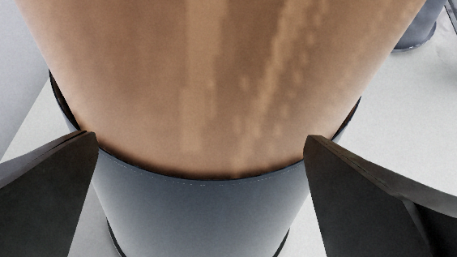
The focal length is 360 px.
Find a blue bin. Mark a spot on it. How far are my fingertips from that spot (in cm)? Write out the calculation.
Where the fingertips would meet: pixel (199, 130), depth ~ 14.4 cm
Blue bin: pixel (221, 251), depth ~ 28.7 cm
Ahead = object depth - fingertip depth = 28.7 - 14.4 = 14.3 cm
Right of the fingertips ~ 1.6 cm
Down from the fingertips ~ 10.9 cm
Distance = sqrt(ahead**2 + right**2 + down**2) = sqrt(14.3**2 + 1.6**2 + 10.9**2) = 18.1 cm
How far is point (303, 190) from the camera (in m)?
0.25
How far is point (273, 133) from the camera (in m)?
0.17
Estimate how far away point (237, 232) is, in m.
0.26
